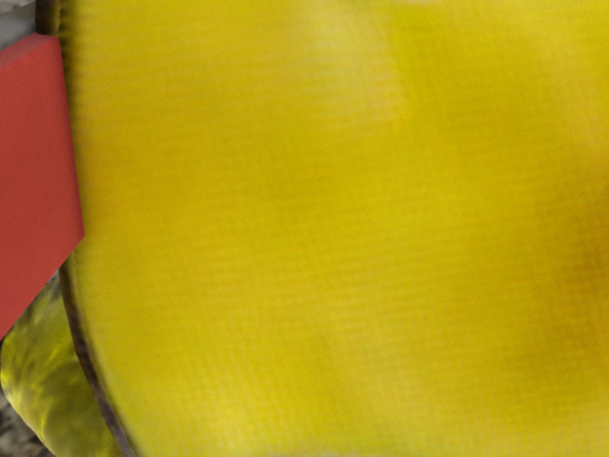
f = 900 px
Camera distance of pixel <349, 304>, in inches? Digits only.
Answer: 3.8
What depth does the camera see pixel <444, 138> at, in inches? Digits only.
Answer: 3.4
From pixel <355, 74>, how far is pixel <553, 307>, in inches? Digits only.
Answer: 1.3
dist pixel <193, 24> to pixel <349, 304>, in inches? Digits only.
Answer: 1.3
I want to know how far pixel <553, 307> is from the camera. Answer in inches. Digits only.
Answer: 3.7
